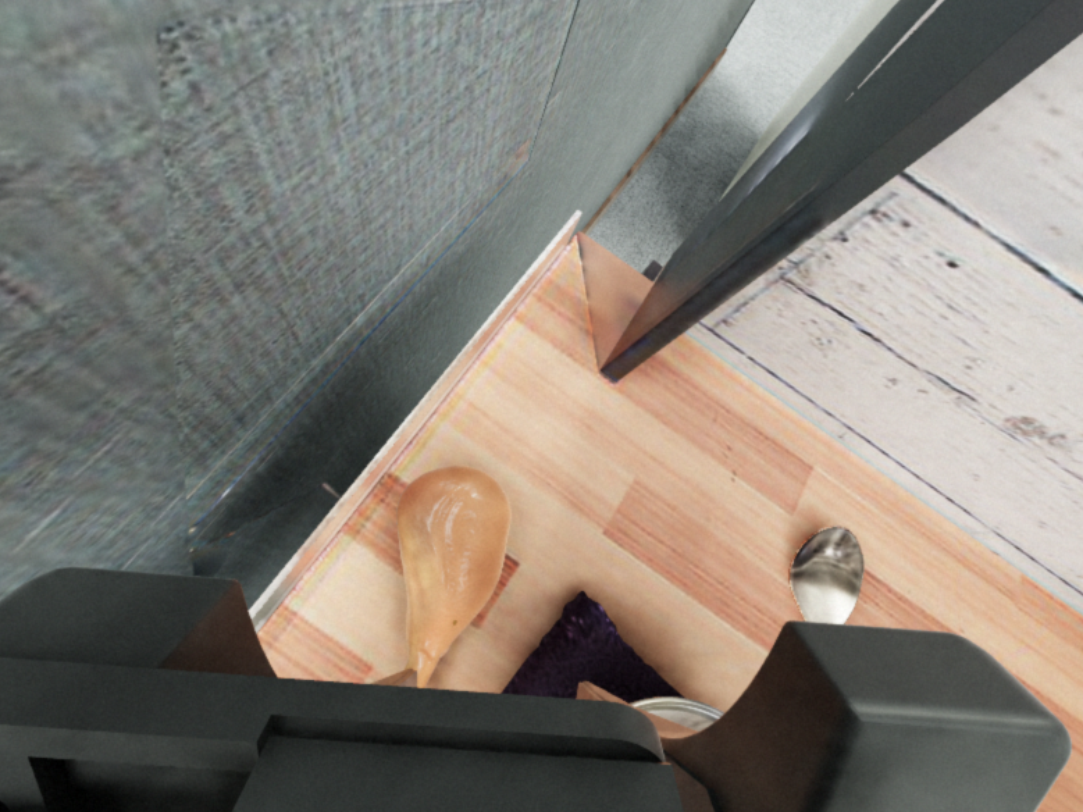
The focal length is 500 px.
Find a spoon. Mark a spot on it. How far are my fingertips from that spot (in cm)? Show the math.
Where the fingertips would meet: at (497, 688), depth ≈ 14.6 cm
Spoon: at (834, 565), depth ≈ 23.4 cm
Ahead = object depth − fingertip depth = 23.4 − 14.6 = 8.8 cm
Right of the fingertips ≈ 15.3 cm
Down from the fingertips ≈ -0.6 cm
Straight-line distance = √(ahead² + right² + down²) = √(8.8² + 15.3² + (-0.6)²) = 17.7 cm
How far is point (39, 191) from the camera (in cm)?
9.2
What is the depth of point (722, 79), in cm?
116.0
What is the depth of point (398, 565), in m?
0.20
